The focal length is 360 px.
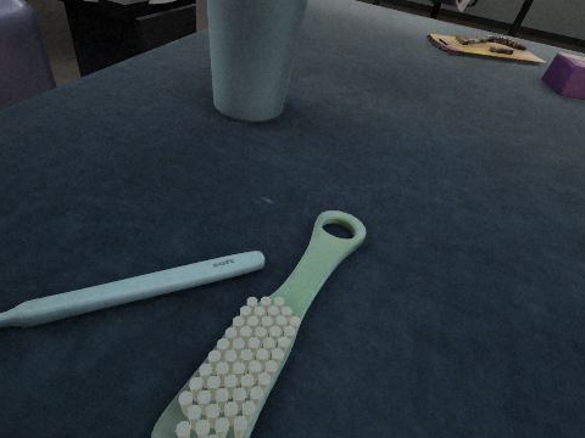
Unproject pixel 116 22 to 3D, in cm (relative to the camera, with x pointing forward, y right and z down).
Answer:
(52.0, -25.8, -28.7)

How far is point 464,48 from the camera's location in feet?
2.031

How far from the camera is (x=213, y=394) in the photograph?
0.433 ft

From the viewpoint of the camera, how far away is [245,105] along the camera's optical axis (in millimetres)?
309

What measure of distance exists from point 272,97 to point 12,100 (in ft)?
1.143

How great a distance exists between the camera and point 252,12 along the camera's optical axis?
0.257 metres

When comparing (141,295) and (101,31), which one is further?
(101,31)

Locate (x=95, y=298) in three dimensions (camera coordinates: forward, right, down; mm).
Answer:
(159, -89, 36)

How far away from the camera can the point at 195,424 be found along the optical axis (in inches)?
4.82

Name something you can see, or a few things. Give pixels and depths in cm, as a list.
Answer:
- toothbrush [68,307]: 15.5 cm
- green brush [206,398]: 12.5 cm

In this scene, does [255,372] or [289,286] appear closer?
[255,372]

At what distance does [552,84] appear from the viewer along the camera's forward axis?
20.96 inches

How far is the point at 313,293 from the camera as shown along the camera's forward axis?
18.3 cm

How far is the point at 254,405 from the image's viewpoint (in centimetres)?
12.5

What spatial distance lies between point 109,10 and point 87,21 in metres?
0.070

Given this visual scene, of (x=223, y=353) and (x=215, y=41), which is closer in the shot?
(x=223, y=353)

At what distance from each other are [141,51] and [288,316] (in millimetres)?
526
